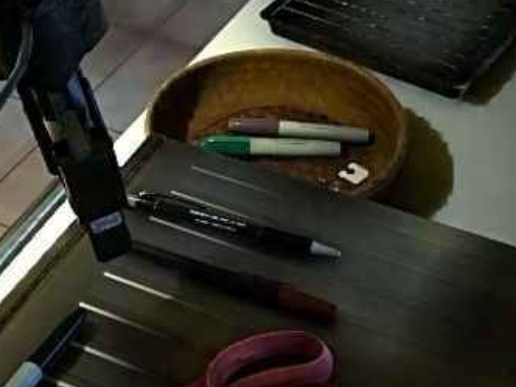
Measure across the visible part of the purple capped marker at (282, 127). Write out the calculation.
Actual size ≈ 13.9 cm
Edge pixels: (228, 124), (369, 133)
Size in the image = √((369 − 228)² + (133 − 124)²) = 141 px
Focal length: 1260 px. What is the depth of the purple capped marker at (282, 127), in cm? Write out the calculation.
Depth = focal length × actual size / size in the image = 1260 × 13.9 / 141 = 124.2 cm
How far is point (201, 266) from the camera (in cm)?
74.4
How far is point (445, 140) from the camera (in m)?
1.262
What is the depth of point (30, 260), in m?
1.133
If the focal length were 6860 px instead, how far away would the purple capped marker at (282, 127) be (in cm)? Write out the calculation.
Depth = focal length × actual size / size in the image = 6860 × 13.9 / 141 = 676.3 cm
